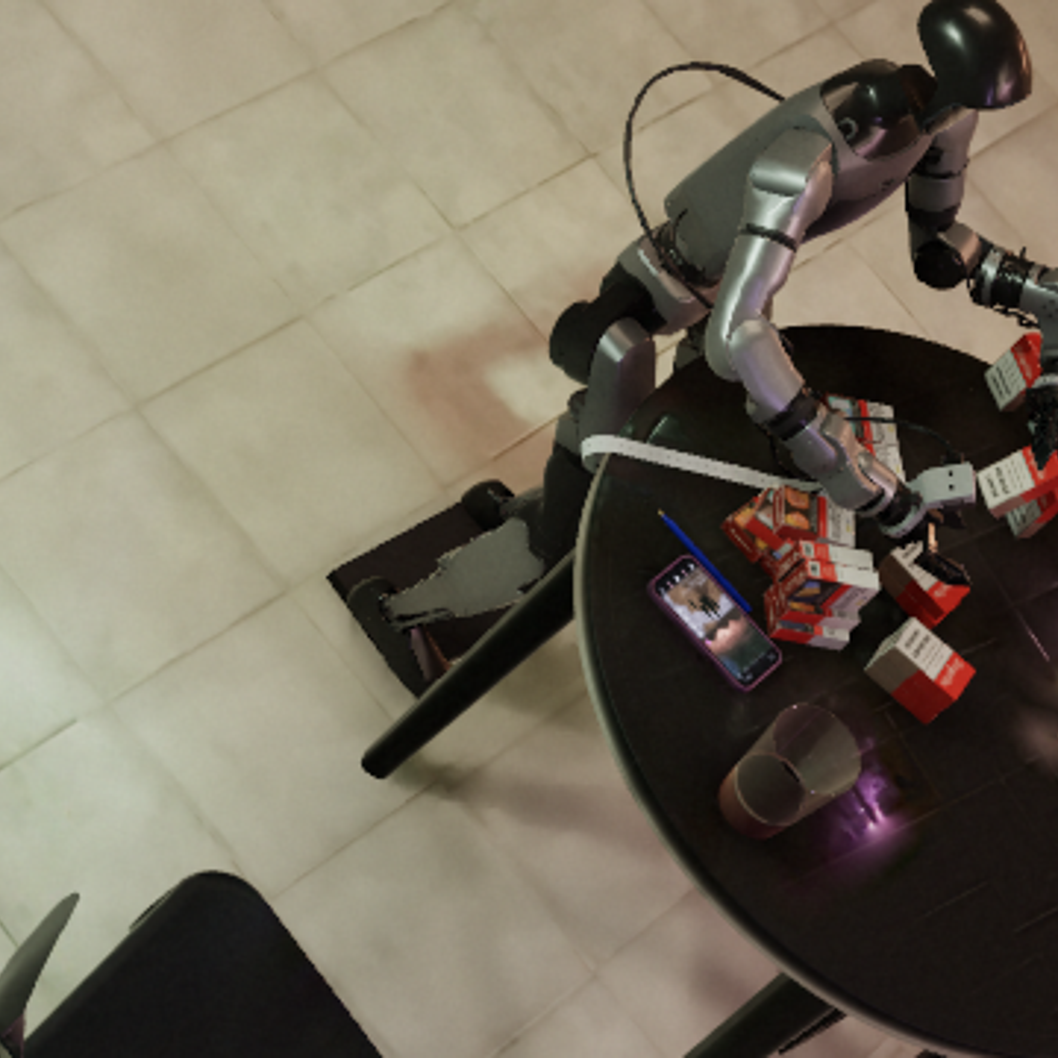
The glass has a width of 0.09m.
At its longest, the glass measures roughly 0.16m.
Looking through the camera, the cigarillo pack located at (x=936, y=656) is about 3.35m away.
